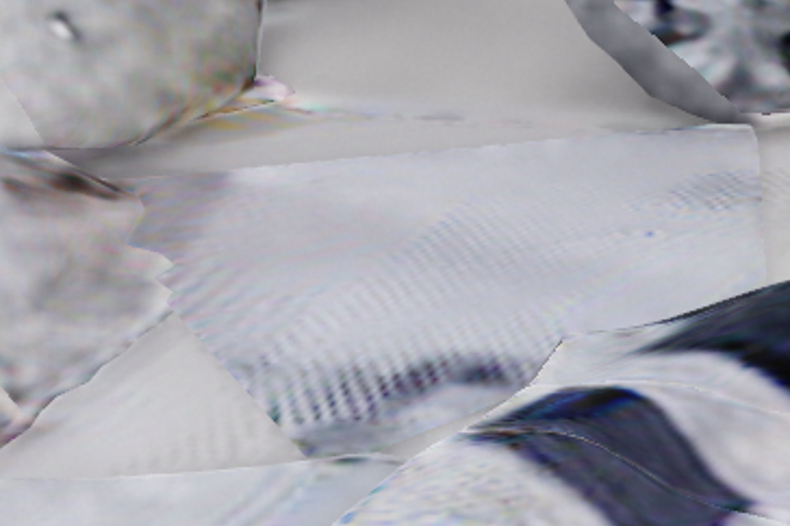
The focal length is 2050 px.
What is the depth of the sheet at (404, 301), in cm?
120.8
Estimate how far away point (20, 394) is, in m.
1.215
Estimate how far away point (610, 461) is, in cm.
89.8
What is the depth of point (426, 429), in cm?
109.8
